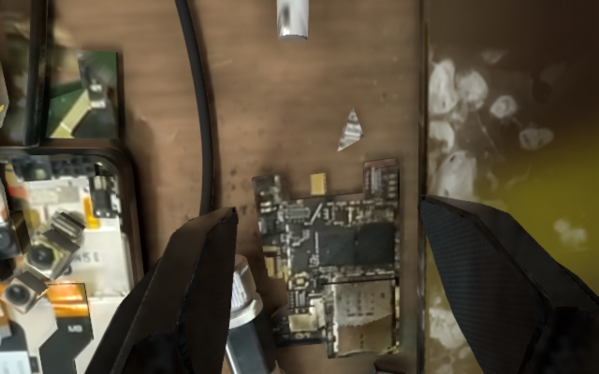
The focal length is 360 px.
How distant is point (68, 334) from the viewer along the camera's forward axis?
118mm

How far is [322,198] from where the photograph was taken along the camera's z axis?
117 mm

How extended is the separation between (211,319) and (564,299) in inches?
2.40

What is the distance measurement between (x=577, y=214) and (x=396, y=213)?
60 millimetres

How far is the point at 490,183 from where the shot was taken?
0.12 m

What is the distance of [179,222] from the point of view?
119mm

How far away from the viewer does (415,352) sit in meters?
0.13

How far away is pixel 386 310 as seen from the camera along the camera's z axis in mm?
124

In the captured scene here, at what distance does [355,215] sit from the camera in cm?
11.8

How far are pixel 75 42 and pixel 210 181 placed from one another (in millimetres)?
57

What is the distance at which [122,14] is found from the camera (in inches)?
4.17

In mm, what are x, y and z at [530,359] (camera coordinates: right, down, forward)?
(39, 29, 61)

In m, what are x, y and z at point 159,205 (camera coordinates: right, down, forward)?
(-0.045, 0.006, 0.118)

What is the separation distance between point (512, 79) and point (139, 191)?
12.1 centimetres
